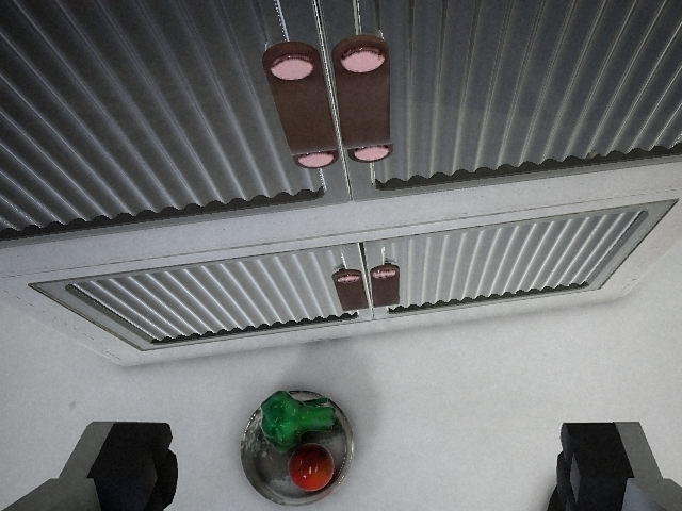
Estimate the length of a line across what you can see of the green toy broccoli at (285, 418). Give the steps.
Actual span ≈ 5.9 cm
Endpoints: (262, 429), (328, 400)
Span in pixels = √((328 − 262)² + (429 − 400)²) = 72 px
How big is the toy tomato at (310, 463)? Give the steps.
Actual span ≈ 3.8 cm
Endpoints: (310, 442), (310, 490)
Span in pixels = 490 − 442 = 48 px
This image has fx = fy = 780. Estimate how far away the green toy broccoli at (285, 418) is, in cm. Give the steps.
Depth = focal length × actual span / span in pixels = 780 × 5.9 / 72 = 63.9 cm
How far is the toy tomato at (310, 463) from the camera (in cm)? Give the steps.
Depth = focal length × actual span / span in pixels = 780 × 3.8 / 48 = 61.8 cm
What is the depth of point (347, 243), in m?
0.464
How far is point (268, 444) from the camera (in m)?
0.671
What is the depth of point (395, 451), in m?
0.672
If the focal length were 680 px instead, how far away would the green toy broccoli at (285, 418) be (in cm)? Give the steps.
Depth = focal length × actual span / span in pixels = 680 × 5.9 / 72 = 55.7 cm
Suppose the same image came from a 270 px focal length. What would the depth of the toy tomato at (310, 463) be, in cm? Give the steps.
Depth = focal length × actual span / span in pixels = 270 × 3.8 / 48 = 21.4 cm
